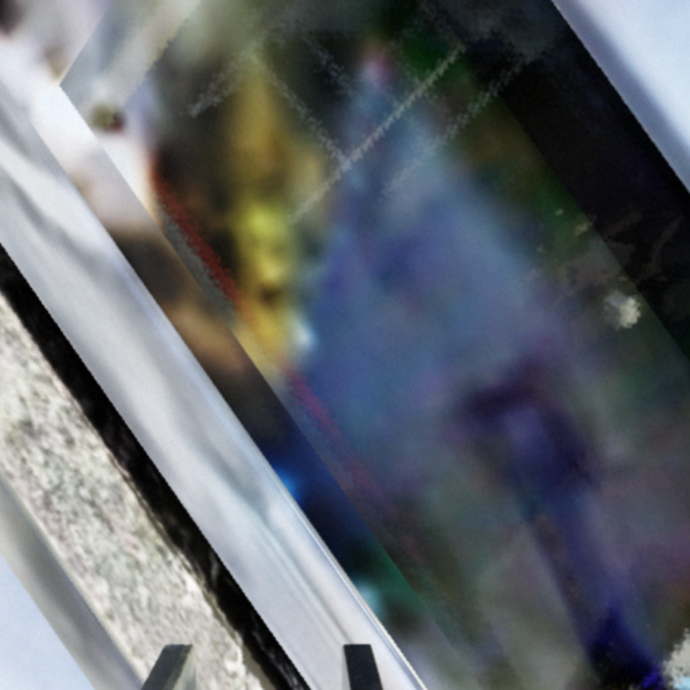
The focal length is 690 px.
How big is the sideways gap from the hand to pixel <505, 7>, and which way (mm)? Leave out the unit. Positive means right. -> 73
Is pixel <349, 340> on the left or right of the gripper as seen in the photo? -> right
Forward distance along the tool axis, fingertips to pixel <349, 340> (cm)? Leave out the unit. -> 13.0
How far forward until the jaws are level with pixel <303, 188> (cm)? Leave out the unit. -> 11.5
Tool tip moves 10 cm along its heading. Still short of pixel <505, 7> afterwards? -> No
